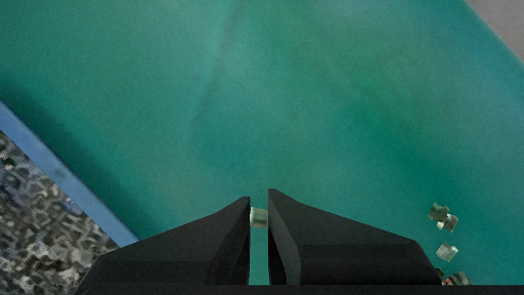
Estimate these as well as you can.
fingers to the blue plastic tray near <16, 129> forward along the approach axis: 13 millimetres.
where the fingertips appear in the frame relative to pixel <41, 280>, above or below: Above.
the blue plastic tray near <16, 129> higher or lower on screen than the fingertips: Higher.
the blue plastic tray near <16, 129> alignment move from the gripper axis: 87 millimetres to the left, 25 millimetres up.
